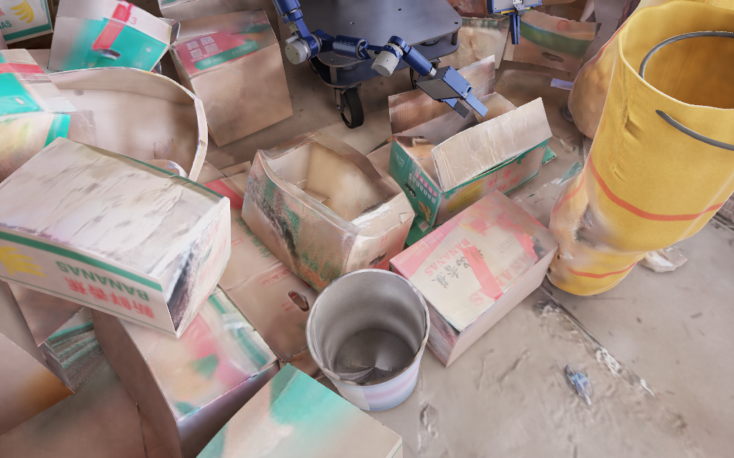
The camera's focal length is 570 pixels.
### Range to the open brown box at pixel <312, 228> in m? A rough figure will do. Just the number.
1.5

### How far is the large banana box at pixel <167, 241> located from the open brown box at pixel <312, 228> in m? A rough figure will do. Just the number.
0.5

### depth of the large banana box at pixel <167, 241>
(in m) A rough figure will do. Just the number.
1.1

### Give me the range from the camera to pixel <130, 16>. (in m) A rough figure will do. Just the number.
1.8

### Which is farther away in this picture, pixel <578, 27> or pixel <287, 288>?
pixel <578, 27>

